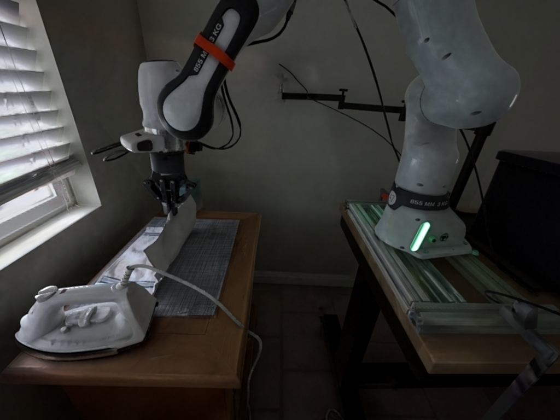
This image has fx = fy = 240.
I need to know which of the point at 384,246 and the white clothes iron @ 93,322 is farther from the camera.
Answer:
point at 384,246
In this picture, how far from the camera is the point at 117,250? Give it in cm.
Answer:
84.3
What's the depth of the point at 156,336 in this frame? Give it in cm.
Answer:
49.1
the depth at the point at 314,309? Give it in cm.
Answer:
133.2
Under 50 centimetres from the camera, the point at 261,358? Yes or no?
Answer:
No
